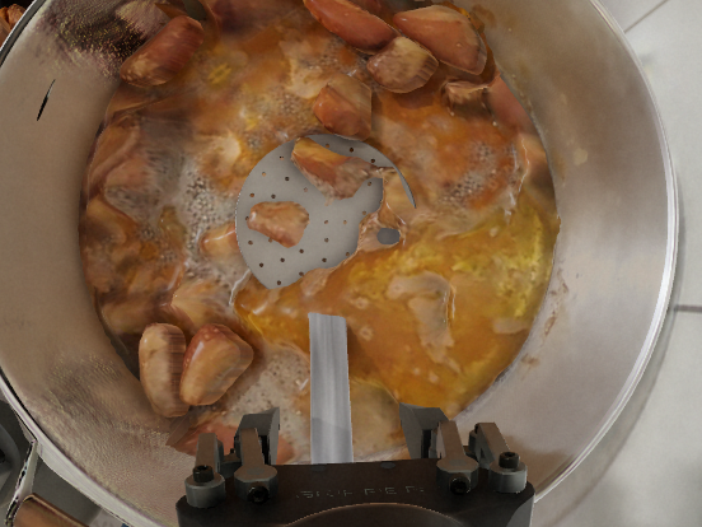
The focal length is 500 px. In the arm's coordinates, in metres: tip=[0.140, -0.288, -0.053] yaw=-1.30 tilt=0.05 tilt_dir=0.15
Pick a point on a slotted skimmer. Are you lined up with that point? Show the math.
Slotted skimmer: at (275, 172)
Going straight down, the gripper lands at: (336, 401)
Error right in the image ~ -0.031 m
Error up in the image ~ 0.131 m
Image right, in the arm's axes = (cos(yaw), sin(yaw)) = (cos(-1.30), sin(-1.30)) = (0.267, -0.964)
Image up, in the arm's axes = (-sin(yaw), cos(yaw)) = (0.964, 0.267)
Move = error right * image right + error up * image up = -0.031 * (0.267, -0.964) + 0.131 * (0.964, 0.267) = (0.118, 0.065) m
Goal = tip + move = (0.140, -0.288) + (0.118, 0.065) = (0.258, -0.223) m
Length of the move = sqrt(0.118**2 + 0.065**2) = 0.135 m
Lined up (within 0.02 m)? 0.135 >= 0.02, so no
